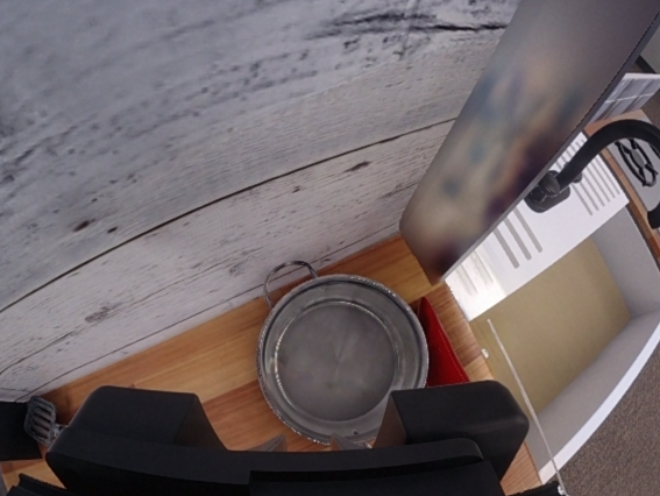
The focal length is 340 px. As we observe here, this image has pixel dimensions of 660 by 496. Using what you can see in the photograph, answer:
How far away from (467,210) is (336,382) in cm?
13.0

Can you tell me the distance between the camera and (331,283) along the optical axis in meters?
0.206

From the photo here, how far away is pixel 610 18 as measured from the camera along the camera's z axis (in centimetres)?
6.6

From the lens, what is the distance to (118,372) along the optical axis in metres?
0.191

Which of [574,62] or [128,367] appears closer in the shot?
[574,62]

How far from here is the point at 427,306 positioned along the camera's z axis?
0.723ft

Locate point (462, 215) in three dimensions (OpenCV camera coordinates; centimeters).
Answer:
(7.4, -1.8, 18.2)

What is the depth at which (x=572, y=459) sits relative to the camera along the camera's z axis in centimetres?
66.2

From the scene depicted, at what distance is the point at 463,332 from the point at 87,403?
0.236 metres

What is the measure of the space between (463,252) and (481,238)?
0.057ft

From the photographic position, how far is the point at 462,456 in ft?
0.110

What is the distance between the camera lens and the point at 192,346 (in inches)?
8.09

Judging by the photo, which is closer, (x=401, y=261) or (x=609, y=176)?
(x=401, y=261)

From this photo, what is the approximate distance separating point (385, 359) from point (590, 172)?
34.2 cm

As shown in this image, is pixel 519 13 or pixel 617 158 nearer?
pixel 519 13

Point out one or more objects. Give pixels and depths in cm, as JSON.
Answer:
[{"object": "silver metal pot", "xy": [309, 335], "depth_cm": 21.6}]

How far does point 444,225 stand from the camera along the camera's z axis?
7.94 inches

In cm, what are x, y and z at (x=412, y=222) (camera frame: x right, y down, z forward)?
(5.8, -1.8, 23.5)
